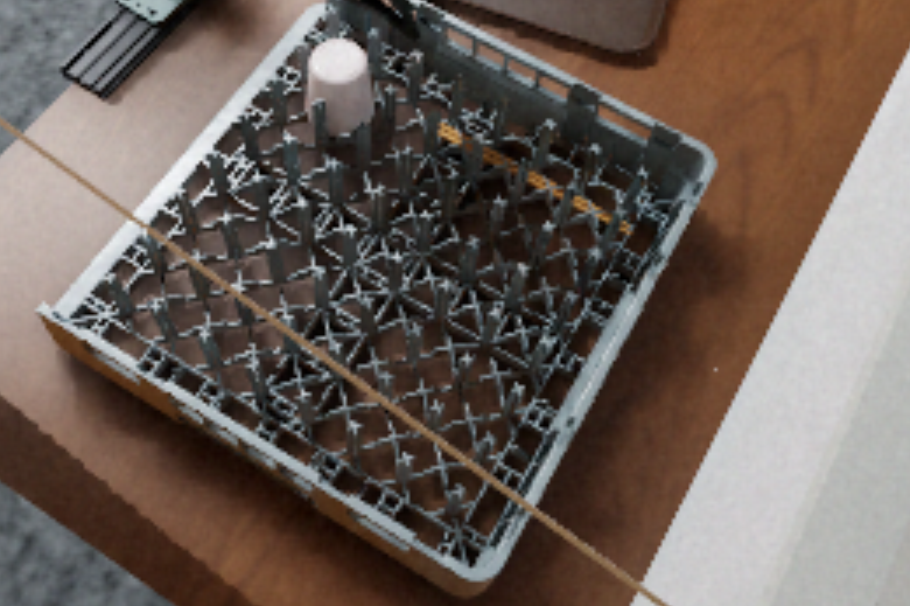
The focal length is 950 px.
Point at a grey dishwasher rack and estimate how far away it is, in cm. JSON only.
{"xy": [652, 155], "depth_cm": 101.6}
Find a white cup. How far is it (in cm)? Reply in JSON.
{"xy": [351, 75], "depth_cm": 96.8}
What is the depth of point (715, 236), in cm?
103.4
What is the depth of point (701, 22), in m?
1.160
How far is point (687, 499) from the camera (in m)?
0.893
